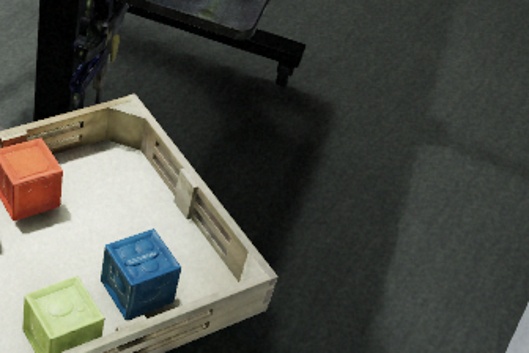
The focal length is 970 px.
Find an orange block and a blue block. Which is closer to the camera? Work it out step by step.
Orange block: pixel (36, 186), depth ≈ 97.7 cm
Blue block: pixel (126, 279), depth ≈ 88.5 cm
Comparison: 88.5 < 97.7
Closer to the camera: blue block
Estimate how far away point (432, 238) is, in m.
2.098
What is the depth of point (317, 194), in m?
2.153
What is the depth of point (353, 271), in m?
1.998
